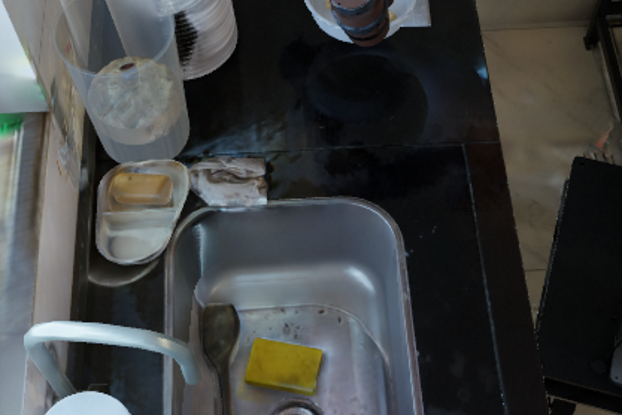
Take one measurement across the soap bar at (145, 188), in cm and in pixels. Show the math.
True span ≈ 8.6 cm
Edges: (113, 188), (173, 188)
Span in the image = 173 - 113 = 60 px
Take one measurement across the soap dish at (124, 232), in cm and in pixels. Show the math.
True span ≈ 12.0 cm
Edges: (96, 211), (180, 211)
Span in the image = 180 - 96 = 84 px
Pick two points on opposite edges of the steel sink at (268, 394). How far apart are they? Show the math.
True span ≈ 34.8 cm
Edges: (162, 403), (420, 382)
Span in the image = sqrt((420 - 162)^2 + (403 - 382)^2) = 259 px
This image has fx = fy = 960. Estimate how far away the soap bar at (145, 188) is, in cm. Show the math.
Depth = focal length * true span / span in the image = 960 * 8.6 / 60 = 137.6 cm
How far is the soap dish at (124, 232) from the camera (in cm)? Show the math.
Depth = focal length * true span / span in the image = 960 * 12.0 / 84 = 137.1 cm
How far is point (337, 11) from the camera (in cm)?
127.2
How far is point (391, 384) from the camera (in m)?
1.487
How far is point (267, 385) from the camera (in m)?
1.482
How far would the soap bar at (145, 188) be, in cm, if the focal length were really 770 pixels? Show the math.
Depth = focal length * true span / span in the image = 770 * 8.6 / 60 = 110.4 cm
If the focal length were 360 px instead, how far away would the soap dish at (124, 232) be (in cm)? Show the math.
Depth = focal length * true span / span in the image = 360 * 12.0 / 84 = 51.4 cm
